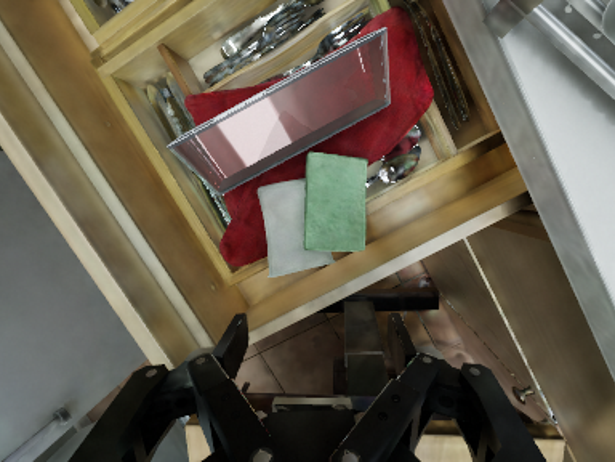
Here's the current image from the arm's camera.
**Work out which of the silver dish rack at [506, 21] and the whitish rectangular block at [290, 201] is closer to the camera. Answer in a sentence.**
When the silver dish rack at [506, 21] and the whitish rectangular block at [290, 201] are compared by distance to the camera, the closer is the silver dish rack.

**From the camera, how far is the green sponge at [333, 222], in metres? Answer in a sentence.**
The green sponge at [333, 222] has a depth from the camera of 0.295 m.

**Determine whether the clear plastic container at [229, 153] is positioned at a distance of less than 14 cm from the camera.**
No.

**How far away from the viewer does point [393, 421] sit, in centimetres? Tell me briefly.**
The camera is separated from point [393, 421] by 8.7 cm.

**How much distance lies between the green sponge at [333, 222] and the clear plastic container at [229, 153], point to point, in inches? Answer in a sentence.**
The green sponge at [333, 222] and the clear plastic container at [229, 153] sit about 4.9 in from each other.

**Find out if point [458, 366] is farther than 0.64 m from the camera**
Yes.

